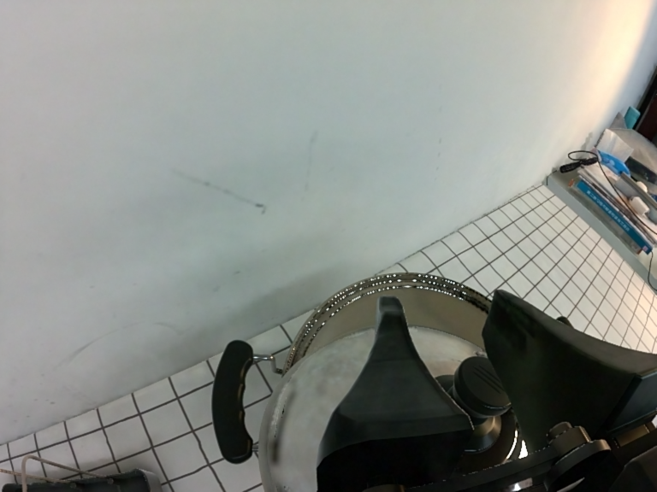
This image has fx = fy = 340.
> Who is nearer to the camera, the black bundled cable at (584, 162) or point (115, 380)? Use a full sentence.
In the depth comparison of the black bundled cable at (584, 162) and point (115, 380), the closer one is point (115, 380).
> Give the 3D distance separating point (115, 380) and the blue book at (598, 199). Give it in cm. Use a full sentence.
The segment joining point (115, 380) and the blue book at (598, 199) has a length of 98.1 cm.
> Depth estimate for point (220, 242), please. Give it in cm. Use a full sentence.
From the lens, point (220, 242) is about 23.9 cm away.
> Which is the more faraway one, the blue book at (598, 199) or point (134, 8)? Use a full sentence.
In terms of distance to the camera, between the blue book at (598, 199) and point (134, 8) the larger belongs to the blue book at (598, 199).
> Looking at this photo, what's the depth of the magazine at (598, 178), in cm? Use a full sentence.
In camera coordinates, the magazine at (598, 178) has a depth of 66.2 cm.
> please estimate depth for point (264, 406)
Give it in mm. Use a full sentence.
The depth of point (264, 406) is 318 mm.
